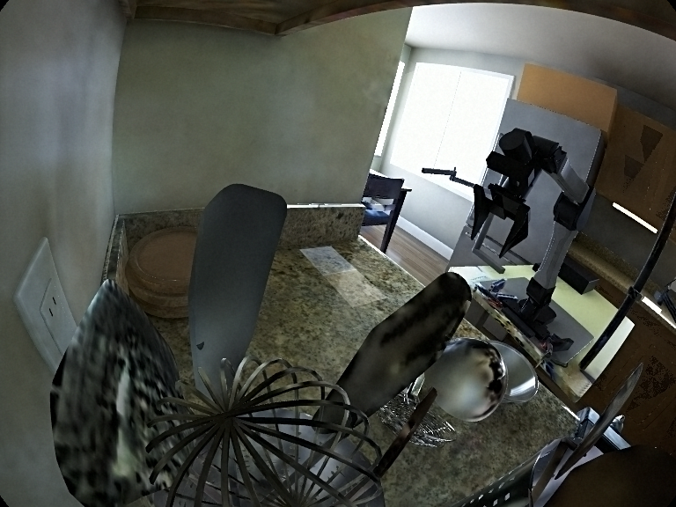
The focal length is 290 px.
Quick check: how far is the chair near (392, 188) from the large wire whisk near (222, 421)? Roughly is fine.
2.34 metres
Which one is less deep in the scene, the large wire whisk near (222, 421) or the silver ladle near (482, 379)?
the large wire whisk
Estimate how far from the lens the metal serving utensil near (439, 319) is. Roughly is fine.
0.16 metres
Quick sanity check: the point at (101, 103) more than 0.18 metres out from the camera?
yes
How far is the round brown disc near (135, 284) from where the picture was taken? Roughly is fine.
0.37 metres
